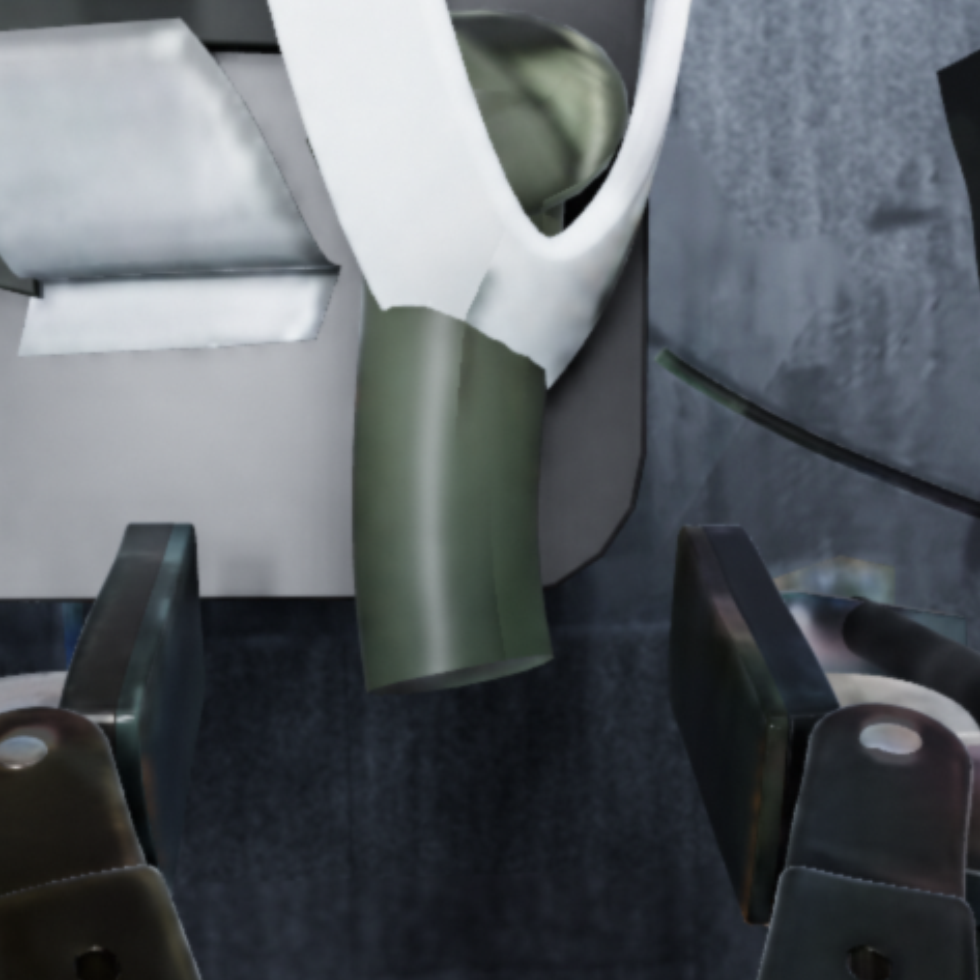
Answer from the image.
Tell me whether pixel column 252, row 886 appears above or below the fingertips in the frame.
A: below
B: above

A

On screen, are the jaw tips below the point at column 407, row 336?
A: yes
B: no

A

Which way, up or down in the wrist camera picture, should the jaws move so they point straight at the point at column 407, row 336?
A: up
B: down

A

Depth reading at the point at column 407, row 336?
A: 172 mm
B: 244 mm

A

